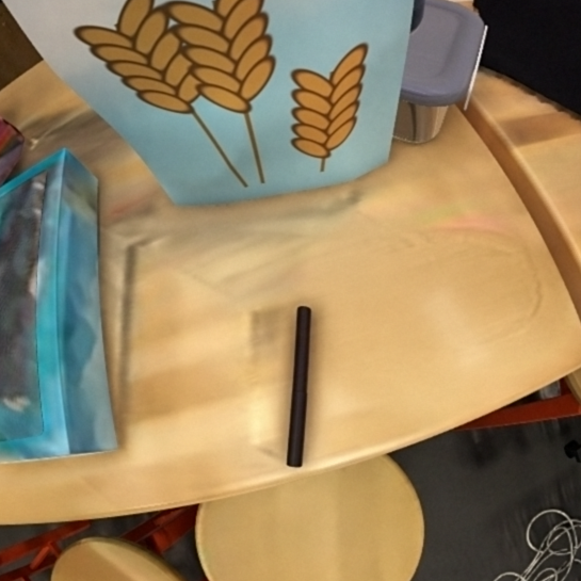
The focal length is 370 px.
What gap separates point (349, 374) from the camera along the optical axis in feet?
0.666

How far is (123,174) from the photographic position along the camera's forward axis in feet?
0.909

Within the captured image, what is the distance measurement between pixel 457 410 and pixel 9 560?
1185 millimetres

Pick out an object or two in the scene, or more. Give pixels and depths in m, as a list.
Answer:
- dark pen (299,372): 0.193 m
- blue box (38,218): 0.212 m

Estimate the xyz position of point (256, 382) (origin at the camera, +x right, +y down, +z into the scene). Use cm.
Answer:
(-1.9, 5.2, 20.8)

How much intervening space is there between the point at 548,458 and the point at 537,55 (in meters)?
1.205

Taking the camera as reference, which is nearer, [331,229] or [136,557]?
[331,229]

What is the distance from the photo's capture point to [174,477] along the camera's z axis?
0.641ft

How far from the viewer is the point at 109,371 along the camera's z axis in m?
0.223

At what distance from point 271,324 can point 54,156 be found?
21.0cm

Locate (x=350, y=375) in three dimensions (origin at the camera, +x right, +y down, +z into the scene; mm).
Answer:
(34, 47, 203)

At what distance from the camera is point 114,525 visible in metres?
1.037

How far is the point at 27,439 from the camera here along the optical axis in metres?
0.163

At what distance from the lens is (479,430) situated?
3.349 ft

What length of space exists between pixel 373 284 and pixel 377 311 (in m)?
0.017

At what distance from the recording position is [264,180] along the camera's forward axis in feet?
0.753

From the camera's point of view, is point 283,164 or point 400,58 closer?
point 400,58

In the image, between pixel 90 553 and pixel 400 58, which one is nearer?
pixel 400 58
